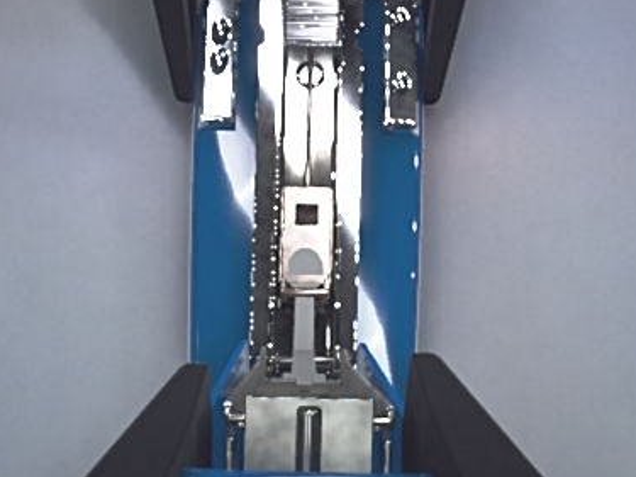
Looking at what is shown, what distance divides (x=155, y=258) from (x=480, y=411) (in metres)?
0.15

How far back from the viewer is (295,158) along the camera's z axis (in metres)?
0.22

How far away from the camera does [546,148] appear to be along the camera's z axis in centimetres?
24.7

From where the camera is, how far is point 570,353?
0.23 meters

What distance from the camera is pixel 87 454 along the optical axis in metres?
0.22

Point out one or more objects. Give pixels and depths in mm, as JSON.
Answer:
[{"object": "blue stapler", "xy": [287, 155], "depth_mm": 218}]

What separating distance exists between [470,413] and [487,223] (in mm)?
152

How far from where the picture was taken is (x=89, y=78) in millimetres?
251

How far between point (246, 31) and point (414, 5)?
42 millimetres

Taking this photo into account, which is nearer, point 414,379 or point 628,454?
point 414,379

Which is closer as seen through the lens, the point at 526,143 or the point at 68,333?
the point at 68,333

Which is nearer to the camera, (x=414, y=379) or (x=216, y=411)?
(x=414, y=379)

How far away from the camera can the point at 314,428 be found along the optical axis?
3.64 inches

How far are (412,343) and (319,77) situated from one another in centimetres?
6.5

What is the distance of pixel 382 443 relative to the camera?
0.305 ft

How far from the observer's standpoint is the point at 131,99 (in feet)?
0.82

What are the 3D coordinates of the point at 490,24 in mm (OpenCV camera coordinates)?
(46, -57, 260)

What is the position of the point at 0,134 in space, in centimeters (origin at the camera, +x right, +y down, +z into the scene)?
(-8.1, -2.6, 24.4)
